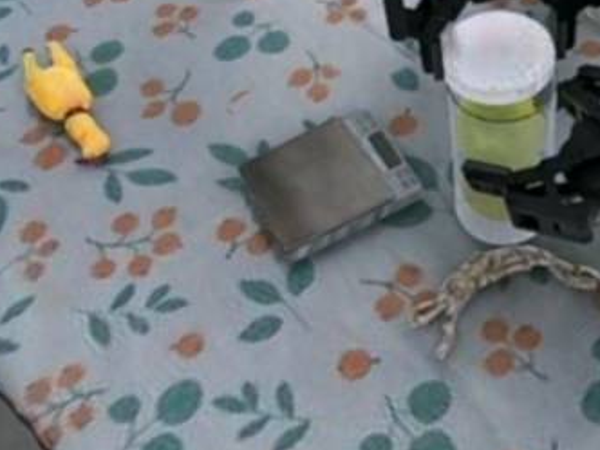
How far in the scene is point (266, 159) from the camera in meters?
0.771

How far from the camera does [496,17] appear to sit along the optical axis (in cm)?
59.6

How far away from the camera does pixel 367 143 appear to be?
765 mm

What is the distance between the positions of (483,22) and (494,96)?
0.065 m

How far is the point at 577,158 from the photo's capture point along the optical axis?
579 millimetres

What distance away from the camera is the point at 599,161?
0.575m

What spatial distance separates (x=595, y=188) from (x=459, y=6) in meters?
0.150

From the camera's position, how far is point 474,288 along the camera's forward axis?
0.673 meters

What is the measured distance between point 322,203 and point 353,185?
29 mm

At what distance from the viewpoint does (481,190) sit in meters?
0.621

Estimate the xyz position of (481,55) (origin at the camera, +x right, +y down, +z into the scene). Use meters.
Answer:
(0.119, -0.112, 0.580)

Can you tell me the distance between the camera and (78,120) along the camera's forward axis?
0.839m

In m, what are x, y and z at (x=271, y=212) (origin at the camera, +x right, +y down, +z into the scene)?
(-0.021, -0.011, 0.740)
